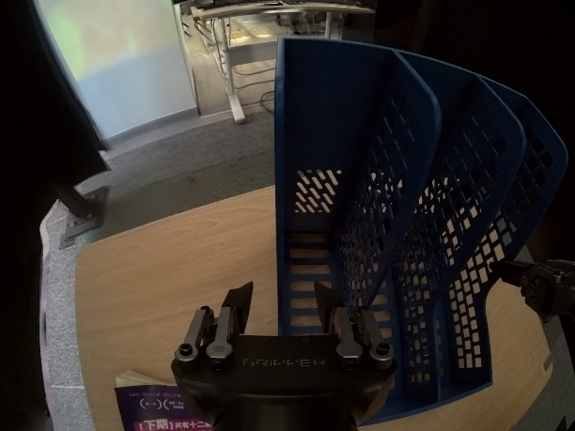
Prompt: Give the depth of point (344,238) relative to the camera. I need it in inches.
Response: 12.1 inches

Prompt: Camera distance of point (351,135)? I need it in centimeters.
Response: 21.0 centimeters

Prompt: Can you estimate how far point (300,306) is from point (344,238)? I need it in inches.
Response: 4.2 inches

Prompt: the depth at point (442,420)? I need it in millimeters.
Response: 209 millimeters

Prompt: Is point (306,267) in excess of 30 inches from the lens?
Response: No

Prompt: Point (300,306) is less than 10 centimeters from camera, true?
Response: No

